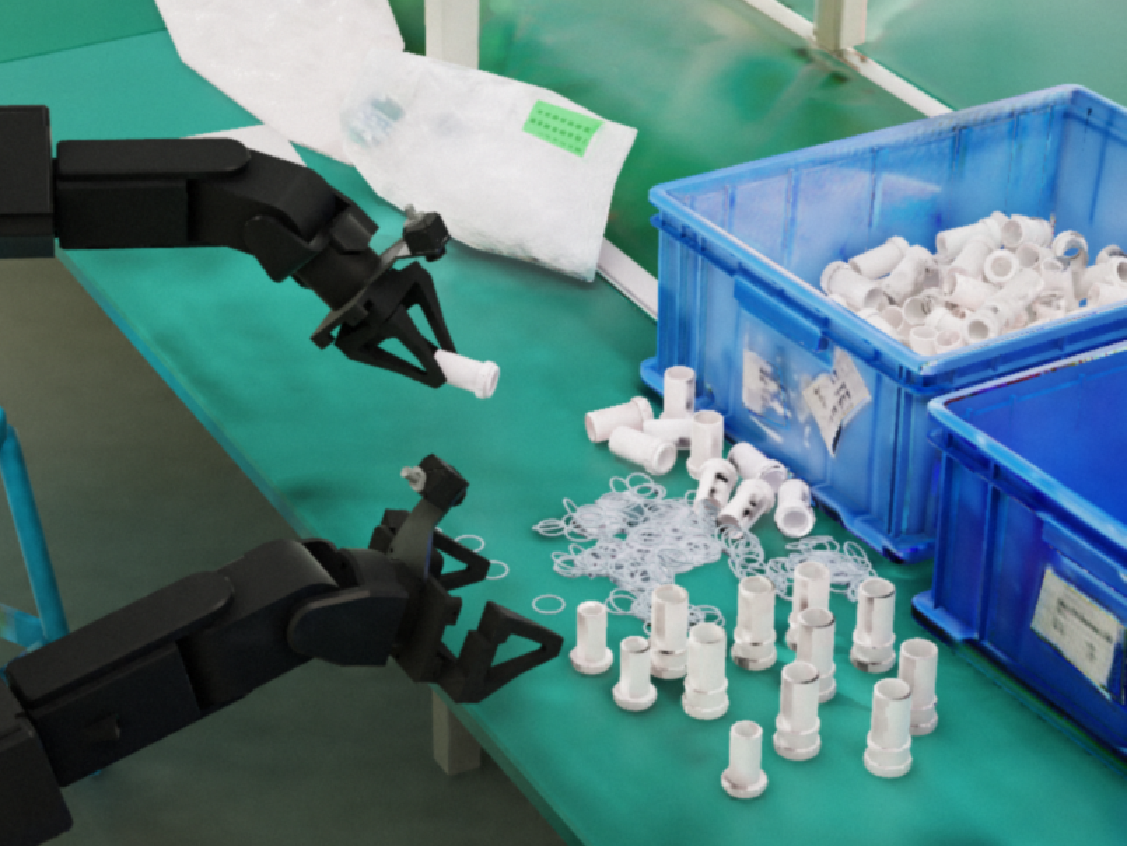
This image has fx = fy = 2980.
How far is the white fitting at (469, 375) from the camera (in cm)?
245.7
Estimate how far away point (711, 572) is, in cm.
222.5
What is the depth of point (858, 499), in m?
2.27
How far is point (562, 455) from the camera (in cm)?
237.6
